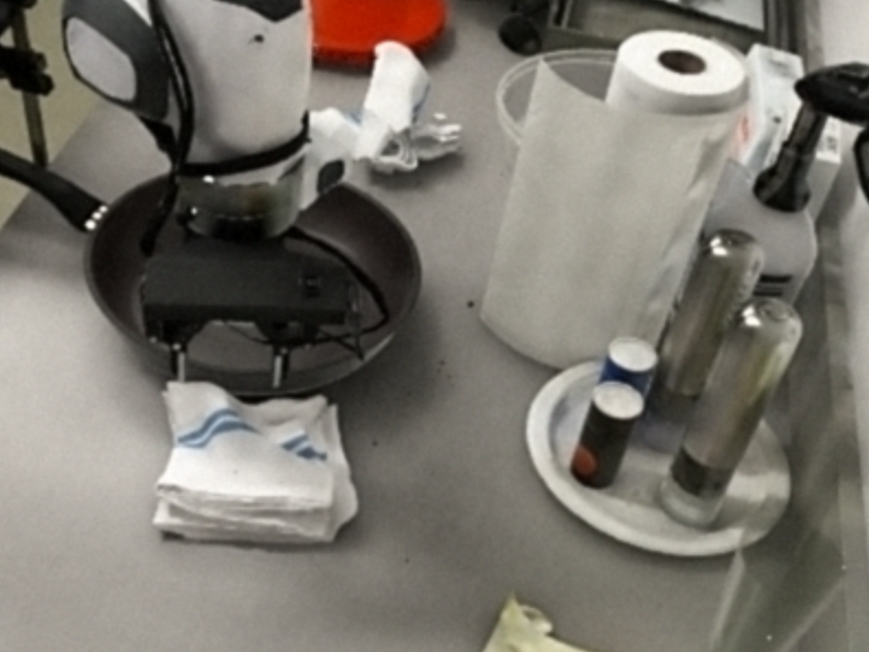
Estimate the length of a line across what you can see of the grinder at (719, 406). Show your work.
Real size ≈ 4.9 cm
Edges: (698, 397), (758, 425)
Size in the image = √((758 − 698)² + (425 − 397)²) = 66 px
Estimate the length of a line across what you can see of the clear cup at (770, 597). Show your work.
Real size ≈ 6.8 cm
Edges: (733, 564), (806, 630)
Size in the image = √((806 − 733)² + (630 − 564)²) = 98 px
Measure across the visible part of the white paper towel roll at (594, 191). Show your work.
Real size ≈ 16.7 cm
Edges: (513, 169), (701, 221)
Size in the image = √((701 − 513)² + (221 − 169)²) = 195 px
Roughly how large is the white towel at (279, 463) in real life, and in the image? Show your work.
Real size ≈ 14.5 cm
Edges: (171, 459), (348, 466)
Size in the image = √((348 − 171)² + (466 − 459)²) = 177 px
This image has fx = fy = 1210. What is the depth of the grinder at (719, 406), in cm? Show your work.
Depth = focal length × real size ÷ size in the image = 1210 × 4.9 ÷ 66 = 89.8 cm
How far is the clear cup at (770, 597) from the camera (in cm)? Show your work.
Depth = focal length × real size ÷ size in the image = 1210 × 6.8 ÷ 98 = 84.0 cm
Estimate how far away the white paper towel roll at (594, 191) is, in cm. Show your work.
Depth = focal length × real size ÷ size in the image = 1210 × 16.7 ÷ 195 = 103.6 cm
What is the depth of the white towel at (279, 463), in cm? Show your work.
Depth = focal length × real size ÷ size in the image = 1210 × 14.5 ÷ 177 = 99.1 cm
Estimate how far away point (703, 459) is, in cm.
96.4
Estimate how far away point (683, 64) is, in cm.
103.7
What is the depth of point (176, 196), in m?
0.78
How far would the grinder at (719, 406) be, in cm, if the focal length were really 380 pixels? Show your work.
Depth = focal length × real size ÷ size in the image = 380 × 4.9 ÷ 66 = 28.2 cm
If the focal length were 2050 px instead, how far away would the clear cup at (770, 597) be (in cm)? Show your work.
Depth = focal length × real size ÷ size in the image = 2050 × 6.8 ÷ 98 = 142.2 cm
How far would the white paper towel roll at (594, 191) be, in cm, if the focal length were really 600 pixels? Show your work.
Depth = focal length × real size ÷ size in the image = 600 × 16.7 ÷ 195 = 51.4 cm
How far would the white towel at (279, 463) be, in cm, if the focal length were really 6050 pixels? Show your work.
Depth = focal length × real size ÷ size in the image = 6050 × 14.5 ÷ 177 = 495.6 cm
